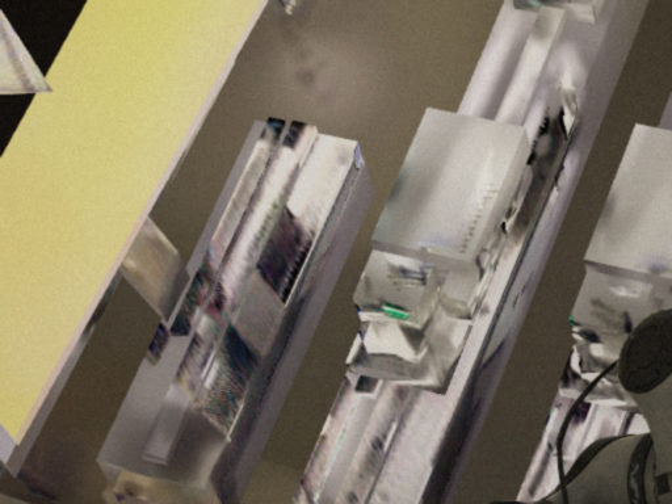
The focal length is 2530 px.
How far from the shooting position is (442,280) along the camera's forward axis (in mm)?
2476

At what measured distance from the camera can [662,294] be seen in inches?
93.95

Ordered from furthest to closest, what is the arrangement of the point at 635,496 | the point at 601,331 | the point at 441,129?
the point at 441,129 → the point at 601,331 → the point at 635,496

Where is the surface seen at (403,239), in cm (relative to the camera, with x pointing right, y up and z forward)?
(6.5, 1.2, 243.8)

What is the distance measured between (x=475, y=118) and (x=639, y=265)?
243mm

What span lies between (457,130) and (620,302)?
0.267 metres

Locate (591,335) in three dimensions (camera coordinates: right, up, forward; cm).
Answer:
(23.7, -7.7, 235.4)

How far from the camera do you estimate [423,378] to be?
2.421m

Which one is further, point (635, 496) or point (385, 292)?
point (385, 292)

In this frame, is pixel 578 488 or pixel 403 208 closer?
pixel 578 488

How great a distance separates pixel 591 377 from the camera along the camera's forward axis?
2.375 metres

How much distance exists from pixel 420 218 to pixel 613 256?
0.639 feet

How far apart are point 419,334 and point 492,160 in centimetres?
19.0

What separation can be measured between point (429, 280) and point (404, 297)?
0.101ft

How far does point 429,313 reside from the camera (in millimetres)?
2424

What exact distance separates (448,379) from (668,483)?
54.5 centimetres

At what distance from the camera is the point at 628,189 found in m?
2.417

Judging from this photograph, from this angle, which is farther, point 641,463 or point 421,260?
point 421,260

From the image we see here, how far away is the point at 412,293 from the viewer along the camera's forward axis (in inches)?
94.24

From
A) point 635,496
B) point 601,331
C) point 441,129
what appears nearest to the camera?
point 635,496

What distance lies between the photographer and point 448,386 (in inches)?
95.75

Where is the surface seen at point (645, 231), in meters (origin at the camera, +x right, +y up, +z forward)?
(0.291, 0.019, 2.388)

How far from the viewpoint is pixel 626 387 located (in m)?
1.920
